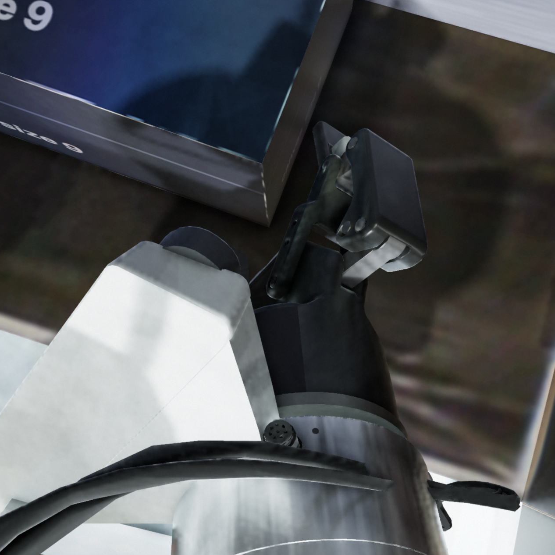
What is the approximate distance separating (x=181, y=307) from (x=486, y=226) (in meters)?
0.308

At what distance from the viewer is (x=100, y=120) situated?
337 millimetres

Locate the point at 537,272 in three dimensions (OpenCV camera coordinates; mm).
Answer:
(165, -3, 420)

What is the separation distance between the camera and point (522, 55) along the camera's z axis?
0.446m

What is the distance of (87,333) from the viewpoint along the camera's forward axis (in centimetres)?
17.6

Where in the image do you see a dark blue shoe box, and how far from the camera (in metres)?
(196, 161), 0.345 metres

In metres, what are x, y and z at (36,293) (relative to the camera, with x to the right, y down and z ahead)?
(-0.154, 0.010, 0.423)

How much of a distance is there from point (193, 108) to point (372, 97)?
0.554ft

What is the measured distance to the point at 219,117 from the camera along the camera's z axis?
1.031 feet

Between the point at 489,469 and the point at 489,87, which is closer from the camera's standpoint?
the point at 489,469

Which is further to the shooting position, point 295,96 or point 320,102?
point 320,102

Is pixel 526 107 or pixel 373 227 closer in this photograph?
pixel 373 227

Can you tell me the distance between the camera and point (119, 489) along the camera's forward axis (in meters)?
0.108

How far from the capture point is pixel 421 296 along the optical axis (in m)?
0.418

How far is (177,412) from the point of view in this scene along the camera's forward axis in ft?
0.609

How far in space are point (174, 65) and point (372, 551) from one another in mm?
239

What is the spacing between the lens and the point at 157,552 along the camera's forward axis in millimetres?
435

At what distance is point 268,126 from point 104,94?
80mm
